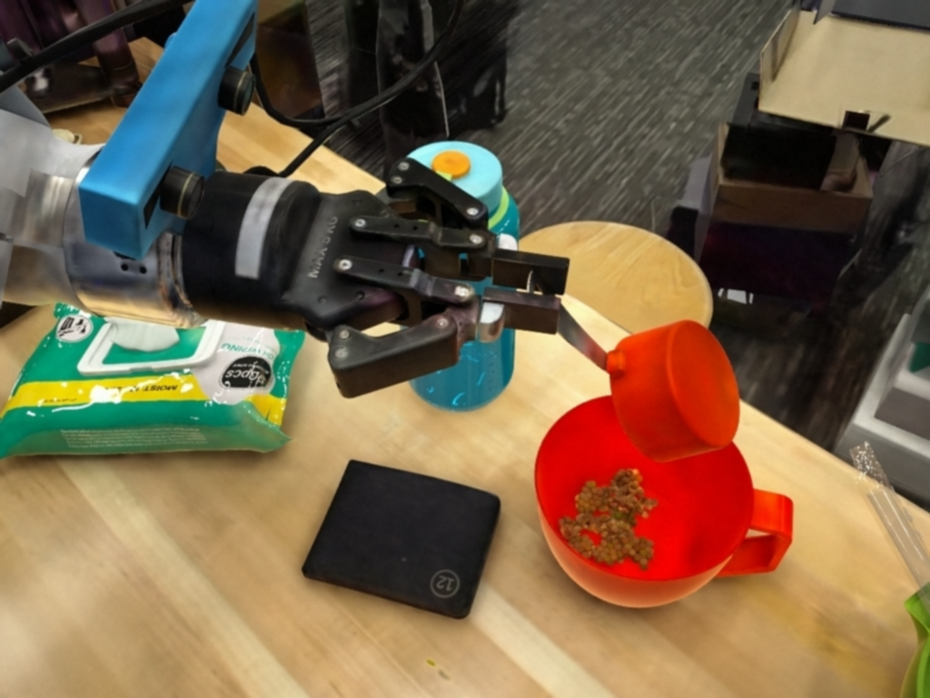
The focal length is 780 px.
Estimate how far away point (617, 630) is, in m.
0.518
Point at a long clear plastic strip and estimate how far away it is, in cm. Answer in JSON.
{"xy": [873, 473], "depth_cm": 44.8}
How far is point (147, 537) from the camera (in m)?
0.572
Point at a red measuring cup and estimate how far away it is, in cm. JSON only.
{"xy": [670, 398], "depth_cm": 39.1}
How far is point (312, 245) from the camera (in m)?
0.380
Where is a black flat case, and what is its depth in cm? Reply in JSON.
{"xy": [390, 551], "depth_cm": 54.2}
